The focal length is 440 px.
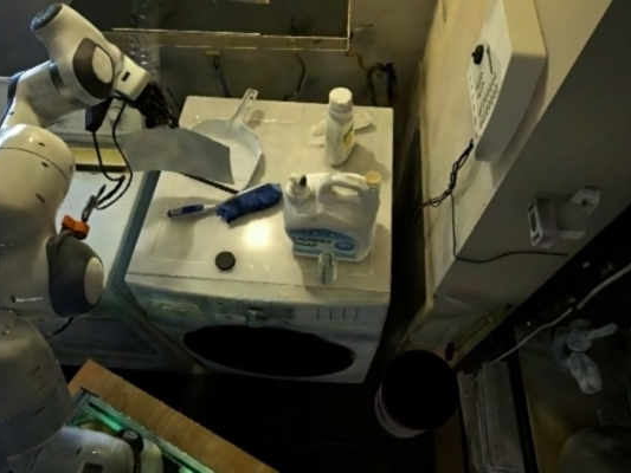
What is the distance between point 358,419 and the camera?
1.906m

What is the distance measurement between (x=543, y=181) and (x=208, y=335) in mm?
965

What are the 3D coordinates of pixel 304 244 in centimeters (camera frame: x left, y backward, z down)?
(2.6, -108.1, 1.9)

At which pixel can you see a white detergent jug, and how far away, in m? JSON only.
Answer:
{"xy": [353, 214], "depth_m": 0.994}

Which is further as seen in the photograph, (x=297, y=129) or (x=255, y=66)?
(x=255, y=66)

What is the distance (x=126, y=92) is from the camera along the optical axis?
2.874 ft

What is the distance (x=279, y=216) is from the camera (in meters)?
1.220

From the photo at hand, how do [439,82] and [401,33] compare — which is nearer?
[439,82]

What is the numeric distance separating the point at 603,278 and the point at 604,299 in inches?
7.43

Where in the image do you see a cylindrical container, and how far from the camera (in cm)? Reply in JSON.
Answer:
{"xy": [409, 386], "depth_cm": 147.9}

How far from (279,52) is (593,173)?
1.237 m

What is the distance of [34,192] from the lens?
59.4 centimetres

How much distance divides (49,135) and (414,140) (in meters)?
1.179

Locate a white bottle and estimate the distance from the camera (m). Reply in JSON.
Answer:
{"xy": [334, 142], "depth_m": 1.220}

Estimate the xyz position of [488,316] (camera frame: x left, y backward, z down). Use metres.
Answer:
(-0.498, -1.242, 0.230)

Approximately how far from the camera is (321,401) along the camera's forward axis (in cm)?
194.7

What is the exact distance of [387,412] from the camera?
4.990 ft

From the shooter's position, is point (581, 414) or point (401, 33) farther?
point (401, 33)

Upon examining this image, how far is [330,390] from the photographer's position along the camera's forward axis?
196.8 centimetres

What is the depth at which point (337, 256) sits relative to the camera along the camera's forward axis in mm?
1120
